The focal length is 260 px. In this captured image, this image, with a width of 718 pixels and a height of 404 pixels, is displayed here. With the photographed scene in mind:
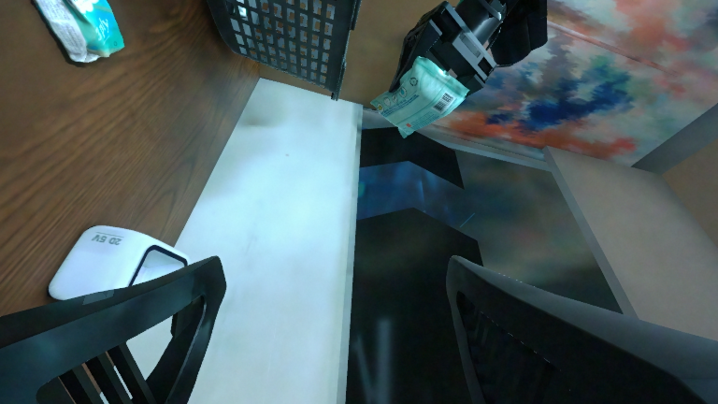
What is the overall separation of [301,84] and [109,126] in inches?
28.25

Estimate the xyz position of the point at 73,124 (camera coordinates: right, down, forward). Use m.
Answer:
(-0.306, -0.083, 0.276)

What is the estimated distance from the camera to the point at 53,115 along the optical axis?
0.836ft

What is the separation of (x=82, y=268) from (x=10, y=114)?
0.552ft

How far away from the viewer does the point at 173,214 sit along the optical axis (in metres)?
0.514

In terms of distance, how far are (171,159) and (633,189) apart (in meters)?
1.682

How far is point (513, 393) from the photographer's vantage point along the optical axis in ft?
0.208

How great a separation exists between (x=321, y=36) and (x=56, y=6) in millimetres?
352

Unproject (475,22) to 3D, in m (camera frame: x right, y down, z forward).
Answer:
(0.135, -0.208, 0.300)

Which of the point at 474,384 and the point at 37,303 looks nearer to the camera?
the point at 474,384

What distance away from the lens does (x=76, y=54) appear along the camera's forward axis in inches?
9.98

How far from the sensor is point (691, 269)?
0.941 metres

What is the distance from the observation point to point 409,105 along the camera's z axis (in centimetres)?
31.6

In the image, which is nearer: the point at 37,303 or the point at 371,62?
the point at 37,303

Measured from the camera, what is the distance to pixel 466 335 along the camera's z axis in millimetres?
86

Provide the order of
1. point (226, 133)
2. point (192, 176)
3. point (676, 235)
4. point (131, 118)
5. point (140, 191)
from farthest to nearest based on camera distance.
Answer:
point (676, 235)
point (226, 133)
point (192, 176)
point (140, 191)
point (131, 118)

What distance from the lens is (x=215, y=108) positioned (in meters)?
0.615
